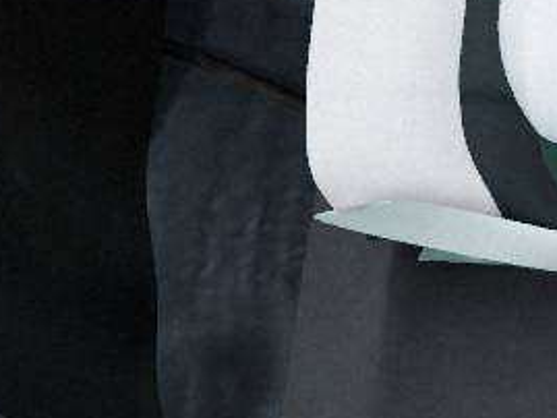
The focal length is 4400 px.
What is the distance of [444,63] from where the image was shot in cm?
180.4

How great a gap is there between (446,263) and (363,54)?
22.8cm

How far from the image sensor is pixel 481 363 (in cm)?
199.3

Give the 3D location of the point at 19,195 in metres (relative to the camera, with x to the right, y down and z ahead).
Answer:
(-0.160, -0.008, 2.718)

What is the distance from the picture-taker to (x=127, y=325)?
9.513 ft

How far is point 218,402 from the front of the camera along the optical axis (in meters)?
2.937

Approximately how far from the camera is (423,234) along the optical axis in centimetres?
182.6

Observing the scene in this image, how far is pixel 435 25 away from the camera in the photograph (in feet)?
5.925

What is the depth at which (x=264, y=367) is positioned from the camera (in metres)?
2.933

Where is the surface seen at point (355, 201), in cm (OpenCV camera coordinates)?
(3.2, -0.3, 182.1)

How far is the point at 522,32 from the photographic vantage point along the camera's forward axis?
1.577 meters

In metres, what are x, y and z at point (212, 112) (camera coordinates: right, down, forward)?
(-0.045, -0.065, 2.987)

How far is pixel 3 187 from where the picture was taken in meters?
2.690
